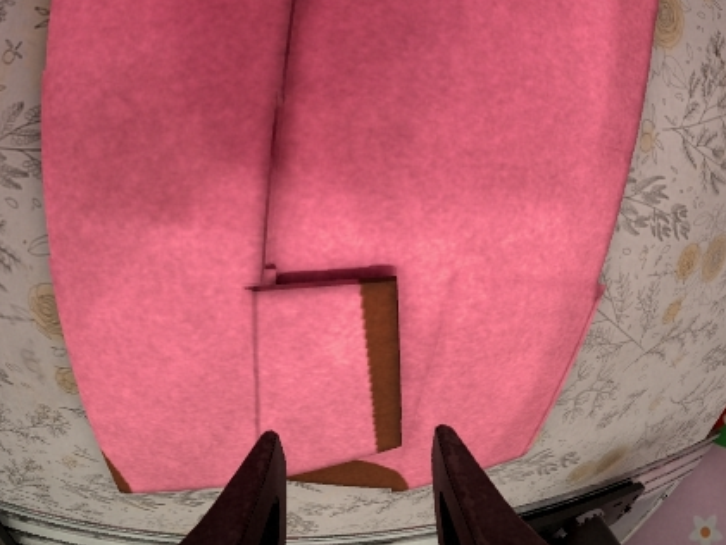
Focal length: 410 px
**Question:** Can you tell how far pixel [78, 25] is from the camera, in centimeters? Answer in JSON.
**Answer:** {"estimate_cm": 9.6}

**Question:** Can you tell how far pixel [187, 476] is from the camera, in centimeters? Answer in JSON.
**Answer:** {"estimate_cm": 18.9}

**Question:** Can you tell how far pixel [500, 125] is from the camera, in centimeters? Answer in JSON.
**Answer:** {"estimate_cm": 14.7}

**Question:** Can you tell how far pixel [502, 161] is from the camera, in centimeters? Answer in JSON.
**Answer:** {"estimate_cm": 15.4}

**Question:** Can you tell how far pixel [38, 135] is from the camera, in centimeters? Answer in JSON.
**Answer:** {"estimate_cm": 11.5}

**Question:** Can you tell how far pixel [59, 242] is from the camera, in centimeters? Answer in JSON.
**Answer:** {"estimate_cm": 12.6}

**Question:** Calculate the distance from pixel [187, 476] to pixel [500, 125]. In centimeters, please. Answer in JSON.
**Answer:** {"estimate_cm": 22.7}

**Question:** Quick one: depth of pixel [216, 463], in centimeters? Answer in JSON.
**Answer:** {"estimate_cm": 18.8}

